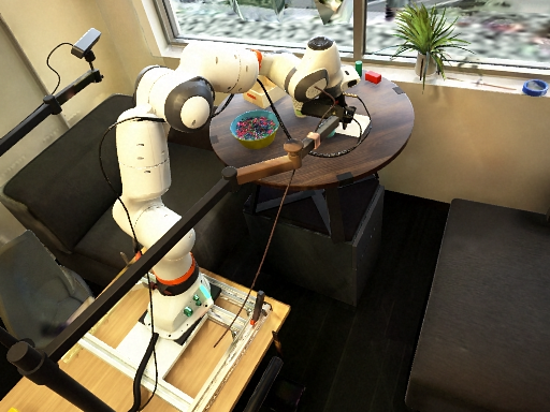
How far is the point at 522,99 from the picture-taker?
1.802m

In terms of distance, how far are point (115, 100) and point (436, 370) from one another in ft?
7.098

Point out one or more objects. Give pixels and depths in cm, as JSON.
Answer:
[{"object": "bowl", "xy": [252, 115], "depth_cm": 150.1}, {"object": "blue tape roll", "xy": [544, 86], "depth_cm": 177.9}, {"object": "potted green plant", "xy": [423, 58], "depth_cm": 187.4}]

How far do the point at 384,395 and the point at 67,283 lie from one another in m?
1.510

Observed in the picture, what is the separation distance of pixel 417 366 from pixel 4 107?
2344 millimetres

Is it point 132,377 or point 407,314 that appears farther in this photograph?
point 407,314

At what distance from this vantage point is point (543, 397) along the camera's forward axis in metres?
1.408

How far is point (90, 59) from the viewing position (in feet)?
4.224

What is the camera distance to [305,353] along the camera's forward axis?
6.534 feet

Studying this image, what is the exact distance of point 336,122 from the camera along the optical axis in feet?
3.255

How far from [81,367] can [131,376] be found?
0.190 meters

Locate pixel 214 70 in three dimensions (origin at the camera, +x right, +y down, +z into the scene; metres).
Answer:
(-0.132, -0.295, 0.886)

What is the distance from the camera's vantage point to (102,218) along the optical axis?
7.296 ft

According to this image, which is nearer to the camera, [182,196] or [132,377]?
[132,377]

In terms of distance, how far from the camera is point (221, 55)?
891 millimetres

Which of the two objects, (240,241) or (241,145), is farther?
(240,241)

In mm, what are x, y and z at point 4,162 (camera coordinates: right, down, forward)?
(-1468, -236, 2217)

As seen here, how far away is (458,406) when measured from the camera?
1.506 m
